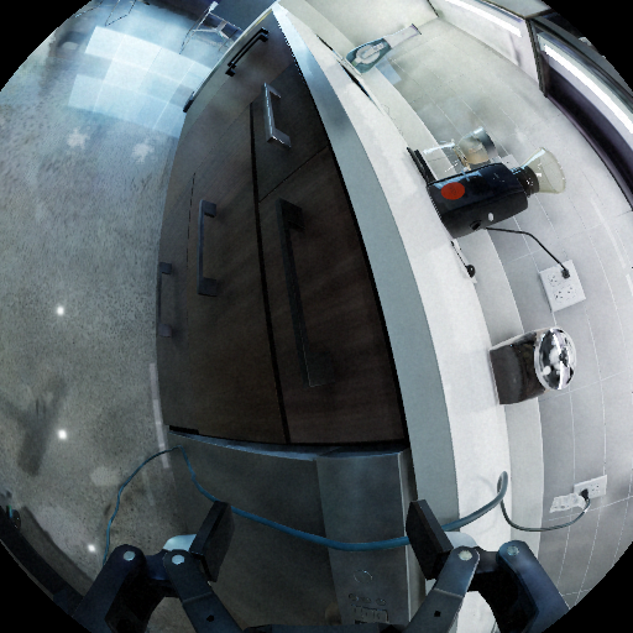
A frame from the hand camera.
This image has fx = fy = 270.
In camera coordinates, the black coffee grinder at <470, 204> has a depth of 19.2 inches.
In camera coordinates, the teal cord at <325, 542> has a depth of 7.2 inches.
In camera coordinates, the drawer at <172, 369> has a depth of 24.6 inches.
